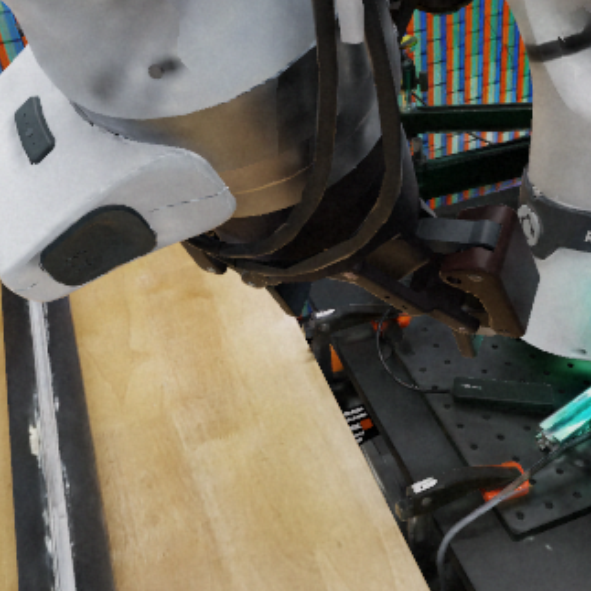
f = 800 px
Depth of the slim dark box seen at (467, 386) minus depth of the spot at pixel (310, 81)?
[a] 11.1 cm
[b] 51.5 cm
[c] 23.9 cm
[b]
Depth of the spot at pixel (15, 482) minus depth of the spot at pixel (37, 156)?
[a] 48.0 cm
[b] 14.6 cm
[c] 32.3 cm
[d] 21.7 cm
[a]
Depth of the black long rail seen at (52, 575) minus depth of the spot at pixel (300, 284)?
[a] 4.1 cm
[b] 12.8 cm
[c] 7.3 cm
[d] 22.6 cm
[d]
Depth of the spot at pixel (374, 467) minus depth of the spot at pixel (85, 94)?
[a] 140.6 cm
[b] 267.0 cm
[a]
Compute the depth of the spot at pixel (343, 107) in camera coordinates.
[a] 20.1 cm
[b] 13.1 cm
[a]
distance the slim dark box seen at (467, 386) and the black long rail seen at (52, 575)
[a] 37.0 cm
[b] 62.0 cm
[a]
Now find how far the spot at pixel (15, 482) is from the spot at pixel (300, 284).
[a] 28.7 cm
[b] 41.7 cm
[b]
